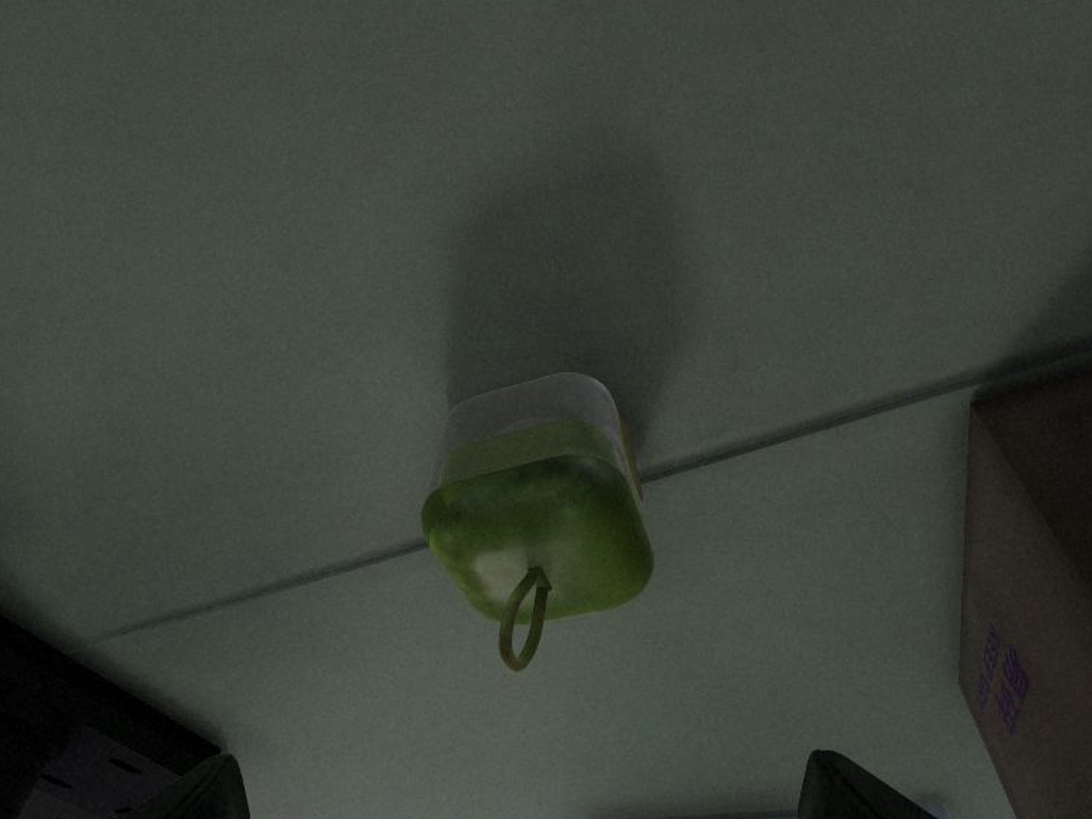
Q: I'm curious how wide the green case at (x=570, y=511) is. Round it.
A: 4 centimetres
